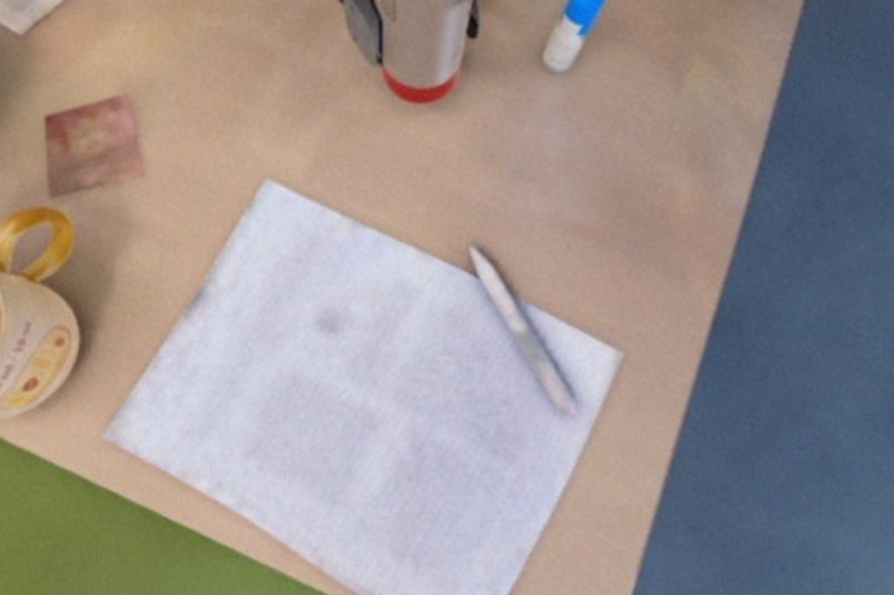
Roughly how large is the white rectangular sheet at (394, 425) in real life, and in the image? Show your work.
Physical size ≈ 29.1 cm
Edge pixels: (183, 315), (553, 508)
Size in pixels = √((553 − 183)² + (508 − 315)²) = 417 px
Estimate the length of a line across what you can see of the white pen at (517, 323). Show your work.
Physical size ≈ 13.6 cm
Edge pixels: (471, 246), (571, 413)
Size in pixels = √((571 − 471)² + (413 − 246)²) = 195 px
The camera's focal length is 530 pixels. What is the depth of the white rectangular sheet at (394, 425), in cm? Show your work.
Depth = focal length × physical size ÷ size in pixels = 530 × 29.1 ÷ 417 = 37.0 cm
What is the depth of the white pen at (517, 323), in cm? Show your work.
Depth = focal length × physical size ÷ size in pixels = 530 × 13.6 ÷ 195 = 37.0 cm
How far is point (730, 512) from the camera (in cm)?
104.0
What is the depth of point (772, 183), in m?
1.253
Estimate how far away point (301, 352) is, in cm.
38.2
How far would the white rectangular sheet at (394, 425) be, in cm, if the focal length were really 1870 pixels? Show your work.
Depth = focal length × physical size ÷ size in pixels = 1870 × 29.1 ÷ 417 = 130.5 cm
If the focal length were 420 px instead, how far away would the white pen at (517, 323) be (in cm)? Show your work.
Depth = focal length × physical size ÷ size in pixels = 420 × 13.6 ÷ 195 = 29.3 cm
